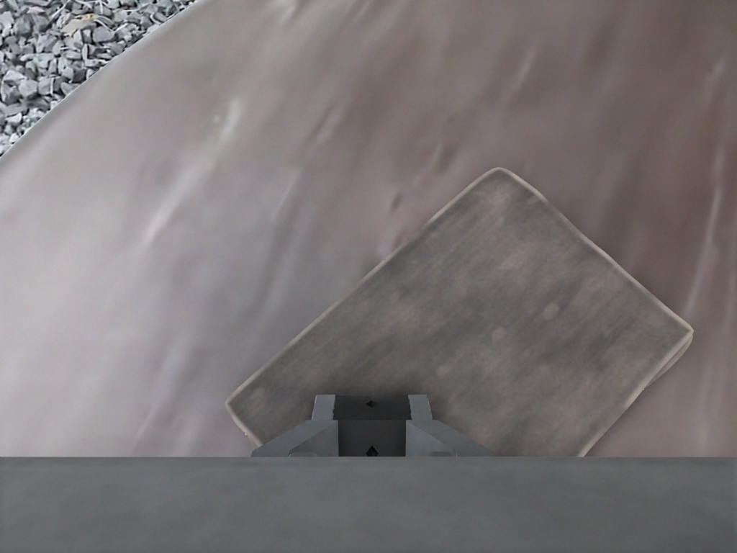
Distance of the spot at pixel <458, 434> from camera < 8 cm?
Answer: No
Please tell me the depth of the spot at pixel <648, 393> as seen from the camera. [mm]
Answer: 175 mm
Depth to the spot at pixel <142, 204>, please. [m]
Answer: 0.20 m
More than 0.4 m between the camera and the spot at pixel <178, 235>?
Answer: No
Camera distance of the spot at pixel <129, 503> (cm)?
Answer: 10 cm
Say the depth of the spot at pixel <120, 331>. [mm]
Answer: 188 mm
